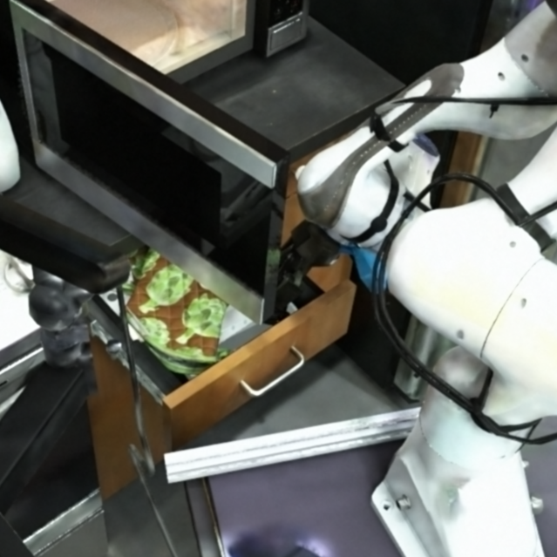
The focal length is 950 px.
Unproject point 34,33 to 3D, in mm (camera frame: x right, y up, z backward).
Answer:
(-310, 311, -1208)

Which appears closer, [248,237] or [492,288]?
[492,288]

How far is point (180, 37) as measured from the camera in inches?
62.37

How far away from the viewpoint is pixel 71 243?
2.405 feet

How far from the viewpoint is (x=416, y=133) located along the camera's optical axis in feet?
3.540

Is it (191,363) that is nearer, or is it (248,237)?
(248,237)

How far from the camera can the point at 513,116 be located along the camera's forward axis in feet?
3.419

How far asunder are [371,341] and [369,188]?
3.490 feet

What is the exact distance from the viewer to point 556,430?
3.873 ft

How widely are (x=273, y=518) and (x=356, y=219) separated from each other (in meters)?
0.362

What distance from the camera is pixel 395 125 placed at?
1.076 metres

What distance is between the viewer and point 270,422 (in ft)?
7.137

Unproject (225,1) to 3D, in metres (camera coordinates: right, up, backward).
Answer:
(-0.087, 0.453, -1.550)

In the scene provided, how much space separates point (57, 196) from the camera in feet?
4.639

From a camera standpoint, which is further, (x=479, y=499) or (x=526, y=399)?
(x=479, y=499)

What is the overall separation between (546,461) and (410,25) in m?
0.774

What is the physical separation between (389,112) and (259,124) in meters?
0.487
